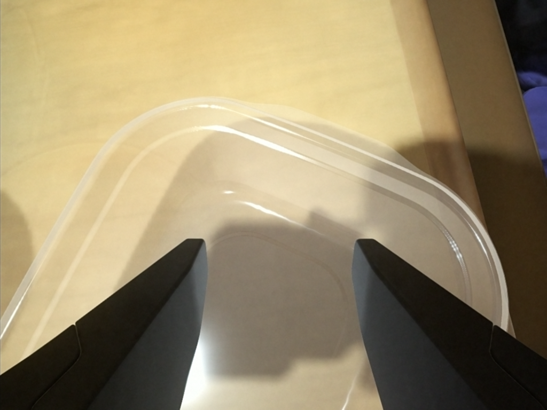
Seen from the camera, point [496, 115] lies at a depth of 26.4 cm.
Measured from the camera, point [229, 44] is 20.0 cm away.
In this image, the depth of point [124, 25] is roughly 20.5 cm.
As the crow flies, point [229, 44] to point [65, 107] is 9.3 cm.
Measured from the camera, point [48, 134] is 19.5 cm away.
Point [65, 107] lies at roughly 19.8 cm from the camera.
